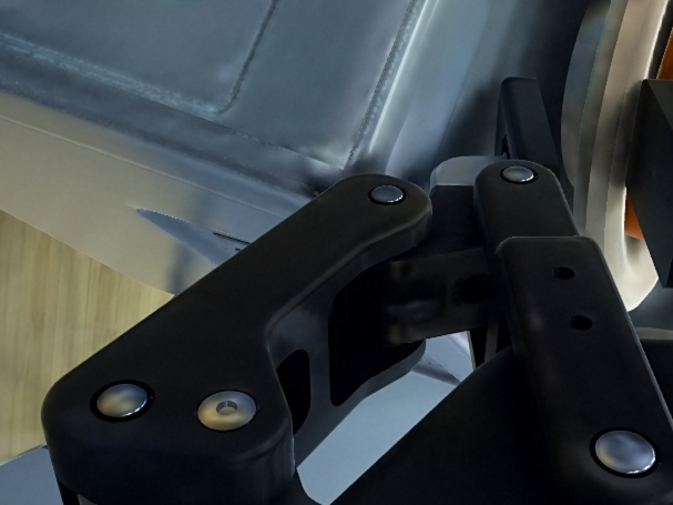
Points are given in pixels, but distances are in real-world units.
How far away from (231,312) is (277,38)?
2.06 inches

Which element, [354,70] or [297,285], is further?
[354,70]

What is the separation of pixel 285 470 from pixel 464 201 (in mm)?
56

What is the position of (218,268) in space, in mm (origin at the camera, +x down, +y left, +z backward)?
(2, 14, -109)

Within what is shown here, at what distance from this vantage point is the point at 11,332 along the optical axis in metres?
0.437

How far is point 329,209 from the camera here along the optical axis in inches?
4.71

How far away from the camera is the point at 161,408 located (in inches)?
3.51

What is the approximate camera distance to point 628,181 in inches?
6.72

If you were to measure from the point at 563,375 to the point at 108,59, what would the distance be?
0.287ft

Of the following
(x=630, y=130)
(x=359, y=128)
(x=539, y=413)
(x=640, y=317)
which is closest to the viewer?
(x=539, y=413)

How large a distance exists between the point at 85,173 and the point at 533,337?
119 millimetres

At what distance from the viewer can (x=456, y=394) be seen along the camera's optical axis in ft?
0.308

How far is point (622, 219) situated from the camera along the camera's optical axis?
18.1 cm

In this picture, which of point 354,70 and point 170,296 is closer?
point 354,70

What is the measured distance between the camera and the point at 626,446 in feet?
0.249

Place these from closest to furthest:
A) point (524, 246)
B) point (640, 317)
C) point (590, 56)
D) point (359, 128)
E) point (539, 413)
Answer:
point (539, 413)
point (524, 246)
point (359, 128)
point (590, 56)
point (640, 317)

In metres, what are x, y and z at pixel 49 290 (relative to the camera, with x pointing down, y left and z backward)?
(0.018, 0.135, -0.451)

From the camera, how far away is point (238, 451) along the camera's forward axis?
8.5 cm

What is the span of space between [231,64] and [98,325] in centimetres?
37.2

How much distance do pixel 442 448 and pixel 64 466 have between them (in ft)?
0.118

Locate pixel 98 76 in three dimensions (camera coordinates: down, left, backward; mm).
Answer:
(-25, 34, -138)

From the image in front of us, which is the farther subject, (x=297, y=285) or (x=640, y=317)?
(x=640, y=317)

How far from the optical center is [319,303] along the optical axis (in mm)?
109
